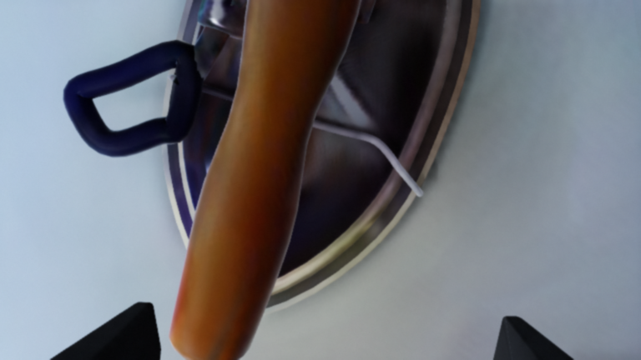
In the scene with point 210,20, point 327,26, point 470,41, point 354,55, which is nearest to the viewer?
point 327,26

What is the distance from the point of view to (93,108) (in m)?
0.215

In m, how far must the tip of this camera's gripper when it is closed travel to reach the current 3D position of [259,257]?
0.065

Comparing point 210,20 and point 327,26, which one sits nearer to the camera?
point 327,26

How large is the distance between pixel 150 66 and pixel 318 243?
0.103 meters

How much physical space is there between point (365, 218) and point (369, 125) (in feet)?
0.145

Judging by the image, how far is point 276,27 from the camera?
0.161 metres

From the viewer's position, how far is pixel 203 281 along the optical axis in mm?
166

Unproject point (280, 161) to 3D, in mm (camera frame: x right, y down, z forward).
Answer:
(-12, -6, 165)

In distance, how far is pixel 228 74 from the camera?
0.770 ft

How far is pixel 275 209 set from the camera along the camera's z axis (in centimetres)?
16.7

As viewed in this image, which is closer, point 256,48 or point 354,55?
point 256,48

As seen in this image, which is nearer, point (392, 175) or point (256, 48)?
point (256, 48)

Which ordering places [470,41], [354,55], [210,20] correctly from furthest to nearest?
[470,41]
[354,55]
[210,20]

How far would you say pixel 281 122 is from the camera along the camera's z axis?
0.534ft

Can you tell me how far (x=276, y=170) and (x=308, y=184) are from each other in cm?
7.0

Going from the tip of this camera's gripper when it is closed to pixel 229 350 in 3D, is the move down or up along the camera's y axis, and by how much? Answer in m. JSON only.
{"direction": "down", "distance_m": 0.023}

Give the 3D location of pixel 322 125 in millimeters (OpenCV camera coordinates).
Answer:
(1, -23, 228)

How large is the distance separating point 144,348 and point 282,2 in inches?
4.08

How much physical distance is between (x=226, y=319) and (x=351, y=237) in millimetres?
98

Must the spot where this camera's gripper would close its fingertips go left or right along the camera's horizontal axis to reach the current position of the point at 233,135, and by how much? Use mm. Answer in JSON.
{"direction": "left", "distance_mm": 28}

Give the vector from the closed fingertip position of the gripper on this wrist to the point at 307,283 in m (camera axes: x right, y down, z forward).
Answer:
(-0.007, 0.021, 0.160)

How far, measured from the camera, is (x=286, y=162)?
0.166 meters

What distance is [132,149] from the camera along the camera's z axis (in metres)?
0.211

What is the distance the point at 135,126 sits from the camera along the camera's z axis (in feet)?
0.690

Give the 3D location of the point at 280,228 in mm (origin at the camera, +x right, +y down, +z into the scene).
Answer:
(-13, 15, 170)
